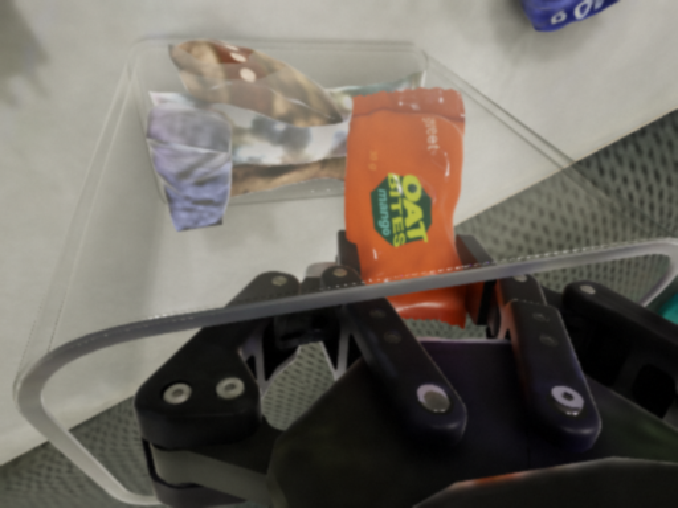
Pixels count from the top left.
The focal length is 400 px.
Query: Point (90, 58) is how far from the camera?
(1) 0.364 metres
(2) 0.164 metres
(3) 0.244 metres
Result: (2)
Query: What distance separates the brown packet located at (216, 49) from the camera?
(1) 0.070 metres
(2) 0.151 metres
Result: (2)
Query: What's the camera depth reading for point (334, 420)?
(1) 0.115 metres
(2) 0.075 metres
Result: (2)
